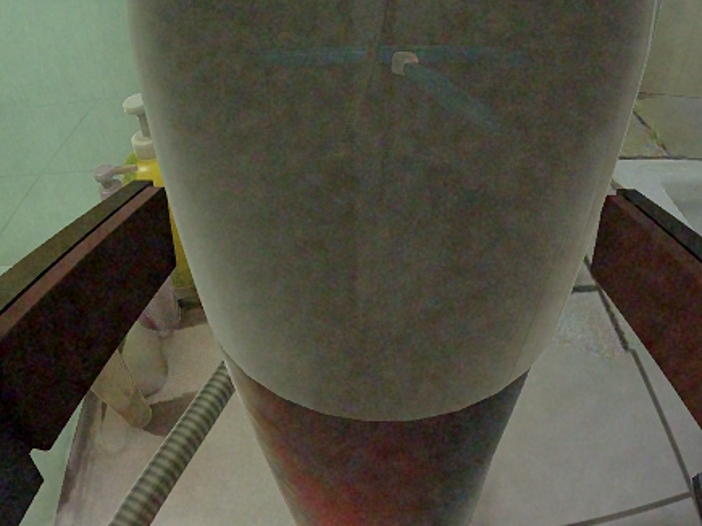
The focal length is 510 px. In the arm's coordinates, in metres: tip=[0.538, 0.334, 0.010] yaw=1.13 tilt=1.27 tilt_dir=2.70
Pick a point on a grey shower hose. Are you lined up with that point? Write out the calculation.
Grey shower hose: at (158, 486)
Spot straight below the gripper: (378, 481)
Error right in the picture ~ -0.076 m
Error up in the picture ~ -0.008 m
Picture right, in the arm's axes = (cos(yaw), sin(yaw)) = (cos(1.13), sin(1.13)) = (0.427, 0.904)
Picture up, in the arm's axes = (-sin(yaw), cos(yaw)) = (-0.904, 0.427)
Move = error right * picture right + error up * picture up = -0.076 * (0.427, 0.904) + (-0.008) * (-0.904, 0.427) = (-0.025, -0.072) m
Target = tip + move = (0.538, 0.334) + (-0.025, -0.072) = (0.513, 0.262) m
Length of the move = sqrt((-0.025)**2 + (-0.072)**2) = 0.076 m
Lined up (within 0.02 m)? 0.076 >= 0.02, so no
